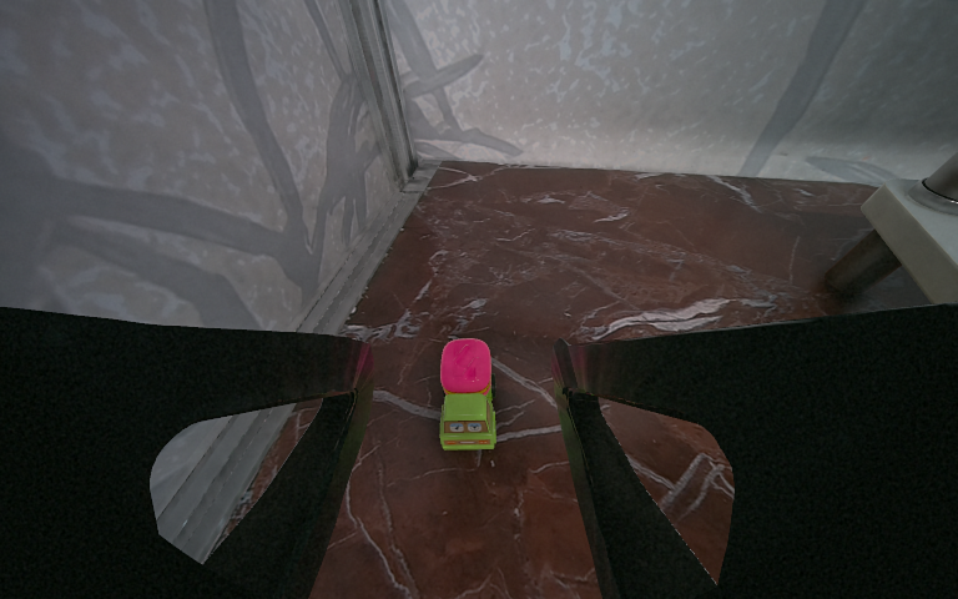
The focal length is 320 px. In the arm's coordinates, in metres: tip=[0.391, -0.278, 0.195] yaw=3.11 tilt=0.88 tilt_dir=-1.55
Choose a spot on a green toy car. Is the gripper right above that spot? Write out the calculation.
Green toy car: at (463, 424)
Spot straight below the gripper: (482, 464)
Offset right in the image ≈ -0.007 m
Offset up in the image ≈ 0.012 m
Image right, in the arm's axes = (cos(yaw), sin(yaw)) = (cos(3.11), sin(3.11)) = (-1.000, 0.032)
Image up, in the arm's axes = (-sin(yaw), cos(yaw)) = (-0.032, -1.000)
Move = offset right · image right + offset up · image up = -0.007 · (-1.000, 0.032) + 0.012 · (-0.032, -1.000) = (0.007, -0.012) m
Goal = tip + move = (0.391, -0.278) + (0.007, -0.012) = (0.398, -0.290) m
Distance to move = √(0.007² + (-0.012)²) = 0.014 m
Lined up (within 0.02 m)? 0.014 < 0.02, so yes
